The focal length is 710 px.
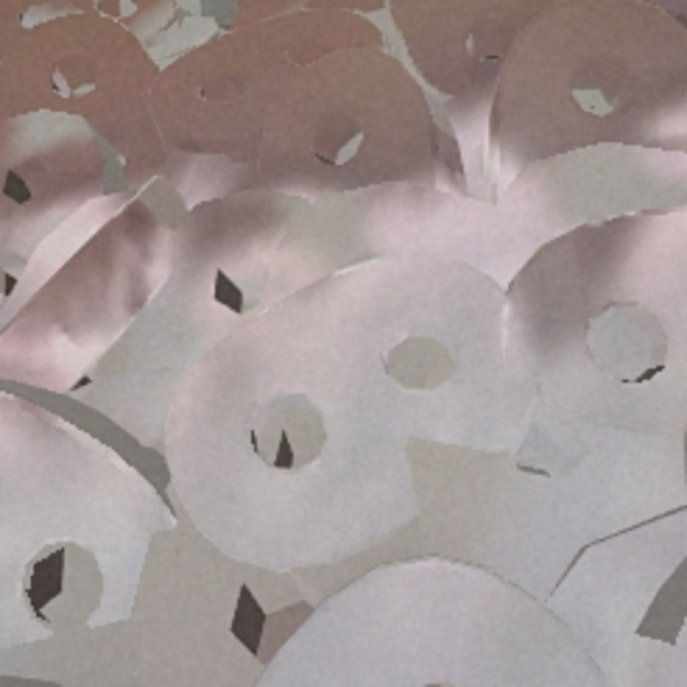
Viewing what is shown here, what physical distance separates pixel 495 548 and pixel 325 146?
33 millimetres

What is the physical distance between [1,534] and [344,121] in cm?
3.7

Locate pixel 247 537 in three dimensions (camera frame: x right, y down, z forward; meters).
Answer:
(-0.005, 0.010, 0.037)

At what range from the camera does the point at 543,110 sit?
50mm

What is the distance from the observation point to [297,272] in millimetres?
46

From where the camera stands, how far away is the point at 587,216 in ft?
0.151

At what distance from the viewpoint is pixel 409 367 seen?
0.143 feet

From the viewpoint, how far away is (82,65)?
6.5 centimetres

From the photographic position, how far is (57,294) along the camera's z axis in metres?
0.043

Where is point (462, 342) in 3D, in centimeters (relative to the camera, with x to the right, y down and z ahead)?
(0.7, 0.0, 4.1)

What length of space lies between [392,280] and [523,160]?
1.5 cm

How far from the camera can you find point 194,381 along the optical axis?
41 millimetres

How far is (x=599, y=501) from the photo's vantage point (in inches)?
1.44

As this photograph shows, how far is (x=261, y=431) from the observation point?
42mm

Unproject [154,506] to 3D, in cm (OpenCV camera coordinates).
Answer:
(-1.0, 0.9, 3.9)
